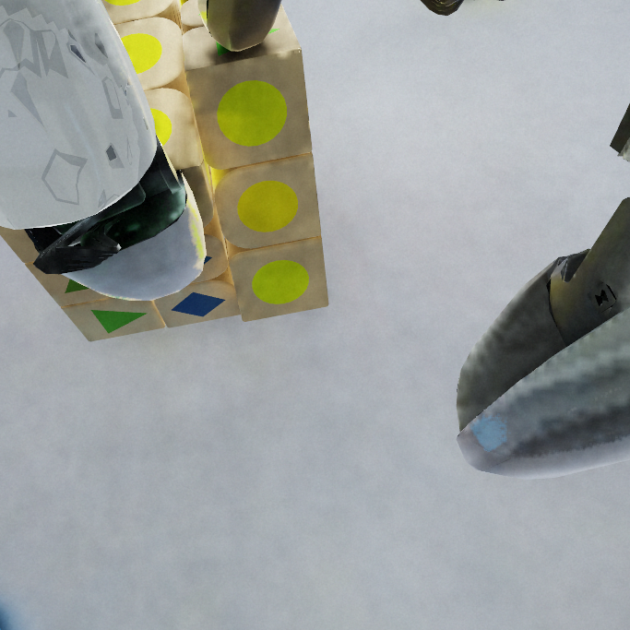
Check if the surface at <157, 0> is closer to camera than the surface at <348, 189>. Yes.
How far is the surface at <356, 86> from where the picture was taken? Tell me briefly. Its depth is about 337mm.
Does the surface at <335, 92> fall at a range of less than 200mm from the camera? No.
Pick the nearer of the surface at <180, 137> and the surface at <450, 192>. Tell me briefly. the surface at <180, 137>
